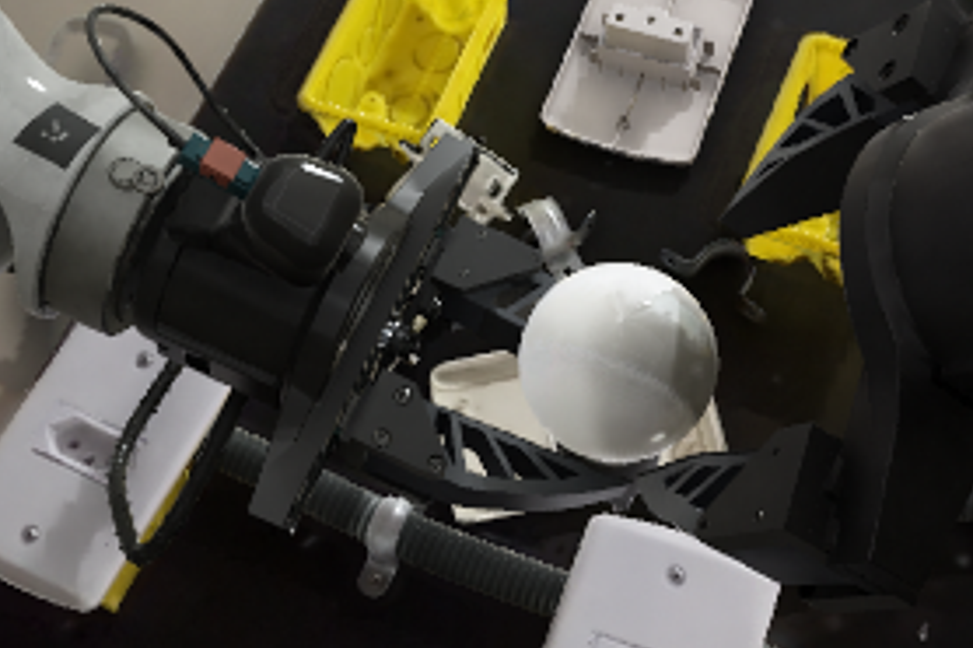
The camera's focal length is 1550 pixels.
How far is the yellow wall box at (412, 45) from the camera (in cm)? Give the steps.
True span ≈ 7.3 cm
Edge pixels: (343, 11), (479, 79)
Span in the image = sqrt((479 - 343)^2 + (79 - 11)^2) = 152 px
Depth = focal length * true span / span in the image = 1550 * 7.3 / 152 = 74.4 cm
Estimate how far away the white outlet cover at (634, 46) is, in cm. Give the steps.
True span ≈ 7.8 cm
Edge pixels: (577, 25), (724, 80)
Span in the image = sqrt((724 - 577)^2 + (80 - 25)^2) = 157 px
Depth = focal length * true span / span in the image = 1550 * 7.8 / 157 = 77.0 cm
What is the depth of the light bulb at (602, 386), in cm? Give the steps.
True span ≈ 5.8 cm
Edge pixels: (553, 436), (692, 296)
Span in the image = sqrt((692 - 553)^2 + (436 - 296)^2) = 197 px
Depth = focal length * true span / span in the image = 1550 * 5.8 / 197 = 45.6 cm
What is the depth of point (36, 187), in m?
0.483
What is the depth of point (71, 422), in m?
0.636
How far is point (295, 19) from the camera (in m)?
0.792
